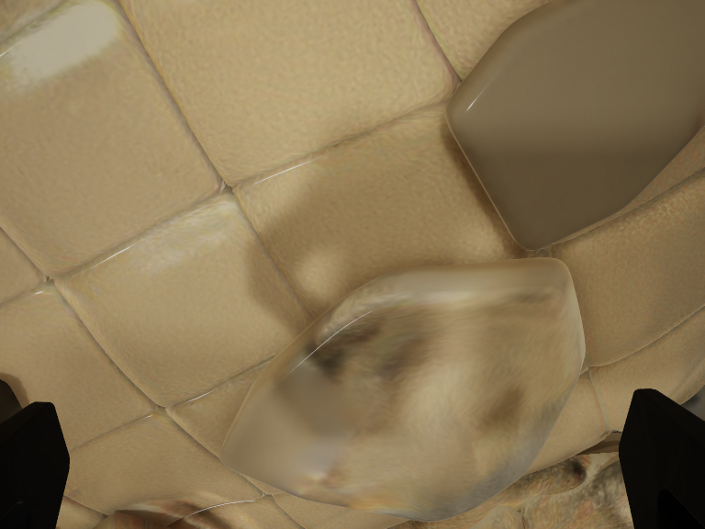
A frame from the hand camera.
Q: Which of these is closer to the viewer: the spot at pixel (366, 35) or the spot at pixel (621, 228)? Answer in a sentence.
A: For the spot at pixel (366, 35) versus the spot at pixel (621, 228), closer to the camera is the spot at pixel (366, 35).
Q: Estimate how far the spot at pixel (337, 175) lies from the spot at pixel (285, 101) in the physical scene. (in inches) Answer in a sentence.
A: The Euclidean distance from the spot at pixel (285, 101) to the spot at pixel (337, 175) measures 0.7 in.
Q: Camera distance of the spot at pixel (154, 39), in inches? Answer in a sentence.
A: The camera sees the spot at pixel (154, 39) at a depth of 5.1 in.
Q: In the actual world, the spot at pixel (445, 304) is how far from the spot at pixel (621, 228), in inches? Answer in a sentence.
A: As the crow flies, the spot at pixel (445, 304) to the spot at pixel (621, 228) is 1.6 in.
